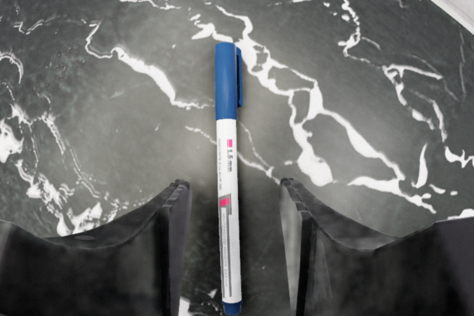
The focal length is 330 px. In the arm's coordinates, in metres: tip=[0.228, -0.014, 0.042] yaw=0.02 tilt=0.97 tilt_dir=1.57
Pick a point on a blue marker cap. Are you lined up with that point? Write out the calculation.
Blue marker cap: pixel (230, 101)
Spot straight below the gripper: (237, 176)
Offset right in the image ≈ -0.003 m
Offset up in the image ≈ 0.037 m
Image right, in the arm's axes = (cos(yaw), sin(yaw)) = (cos(0.02), sin(0.02)) = (1.000, 0.020)
Image up, in the arm's axes = (-sin(yaw), cos(yaw)) = (-0.020, 1.000)
Move = offset right * image right + offset up * image up = -0.003 * (1.000, 0.020) + 0.037 * (-0.020, 1.000) = (-0.004, 0.037) m
Target = tip + move = (0.228, -0.014) + (-0.004, 0.037) = (0.224, 0.023) m
Distance to move = sqrt((-0.004)^2 + 0.037^2) = 0.037 m
Lined up (within 0.02 m)? 0.037 >= 0.02, so no
